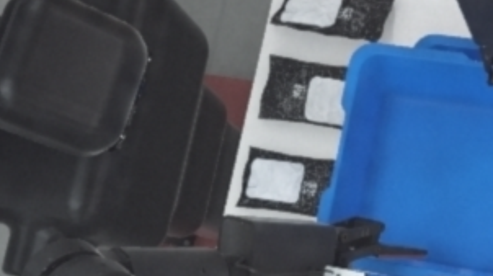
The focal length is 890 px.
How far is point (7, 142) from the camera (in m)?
1.05
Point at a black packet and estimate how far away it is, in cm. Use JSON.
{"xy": [333, 22], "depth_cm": 104.5}
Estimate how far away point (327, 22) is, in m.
1.05
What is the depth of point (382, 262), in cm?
85.5
